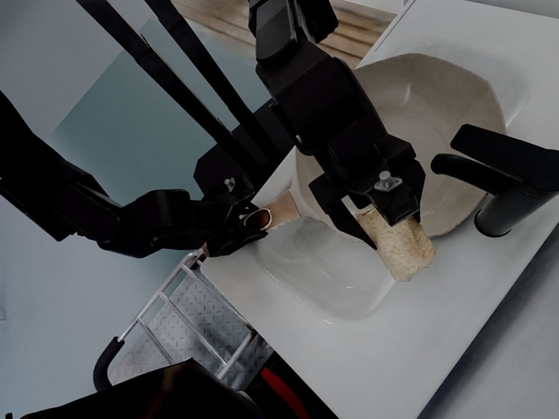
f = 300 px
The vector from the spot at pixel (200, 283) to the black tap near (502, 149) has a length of 1.05 meters.
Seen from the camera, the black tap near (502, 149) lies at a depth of 0.29 meters.
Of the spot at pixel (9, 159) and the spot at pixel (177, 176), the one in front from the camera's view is the spot at pixel (9, 159).
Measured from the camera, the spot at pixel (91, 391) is 1.48 meters away.
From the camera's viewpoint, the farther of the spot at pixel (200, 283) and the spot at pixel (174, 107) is the spot at pixel (174, 107).
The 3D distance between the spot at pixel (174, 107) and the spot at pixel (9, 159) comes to 1.60 meters.
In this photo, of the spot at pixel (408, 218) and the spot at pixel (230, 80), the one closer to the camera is the spot at pixel (408, 218).
